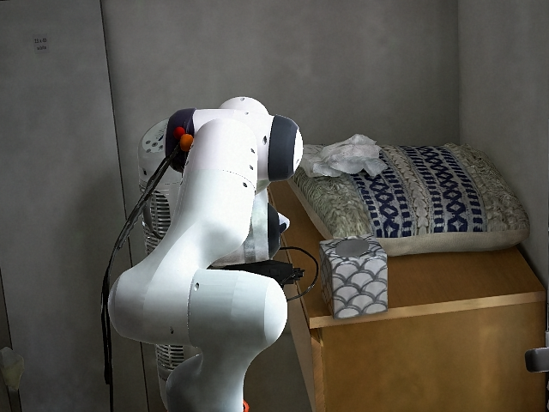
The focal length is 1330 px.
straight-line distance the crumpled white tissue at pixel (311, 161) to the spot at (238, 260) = 0.52 m
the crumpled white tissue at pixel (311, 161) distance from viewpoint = 2.88 m
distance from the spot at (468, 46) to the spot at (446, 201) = 0.55 m
